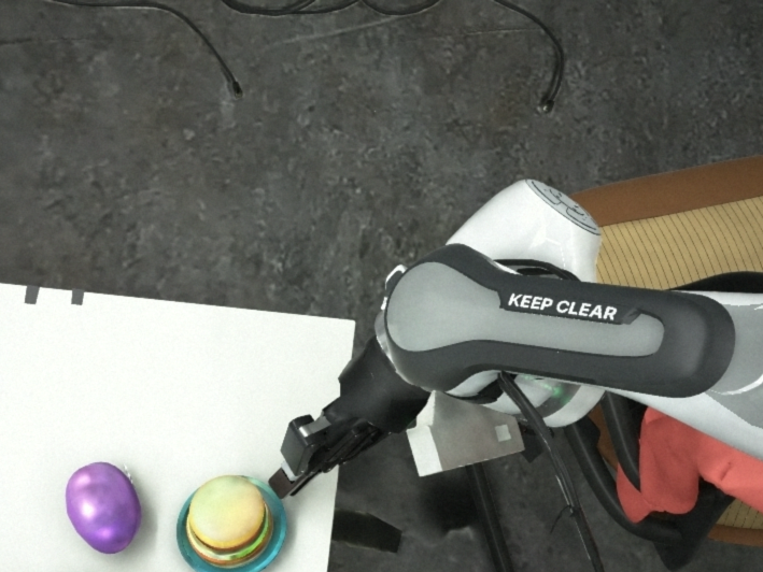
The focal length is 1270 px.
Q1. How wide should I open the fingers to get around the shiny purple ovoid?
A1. 6.2 cm.

